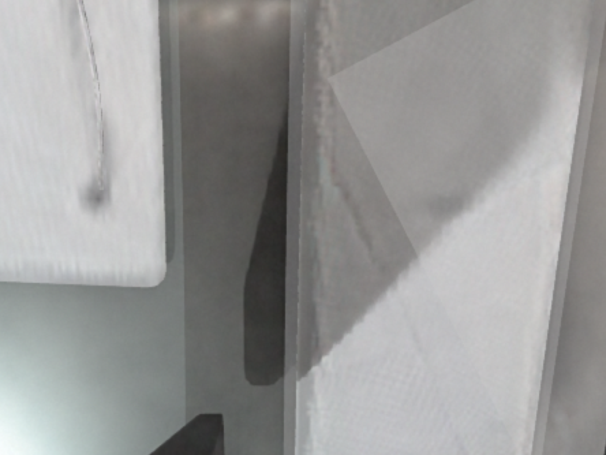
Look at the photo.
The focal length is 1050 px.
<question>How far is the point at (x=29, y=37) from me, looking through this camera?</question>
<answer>Depth: 11.2 cm.</answer>
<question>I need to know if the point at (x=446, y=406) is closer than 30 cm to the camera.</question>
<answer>Yes</answer>
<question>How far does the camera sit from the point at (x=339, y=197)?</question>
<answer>Looks like 11.9 cm.</answer>
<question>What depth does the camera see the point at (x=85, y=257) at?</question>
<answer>It's 12.1 cm away.</answer>
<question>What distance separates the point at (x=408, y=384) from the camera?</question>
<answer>Around 12.8 cm.</answer>
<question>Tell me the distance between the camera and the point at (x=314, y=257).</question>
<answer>About 12.2 cm from the camera.</answer>
